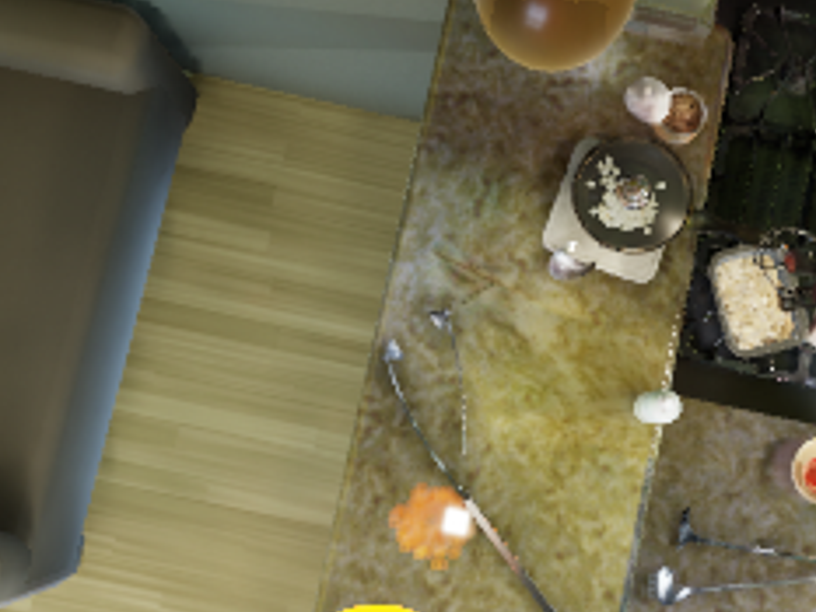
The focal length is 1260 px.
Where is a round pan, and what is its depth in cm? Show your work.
Pixel: (649, 190)
Edge pixels: (575, 194), (689, 194)
Apparent size = 689 - 575 = 114 px
Physical size ≈ 18.8 cm
Depth = focal length * physical size / apparent size = 1260 * 18.8 / 114 = 207.8 cm
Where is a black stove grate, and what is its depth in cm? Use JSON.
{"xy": [730, 110], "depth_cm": 229.6}
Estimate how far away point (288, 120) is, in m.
3.198
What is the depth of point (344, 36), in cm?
259.4
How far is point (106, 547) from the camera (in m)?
3.040
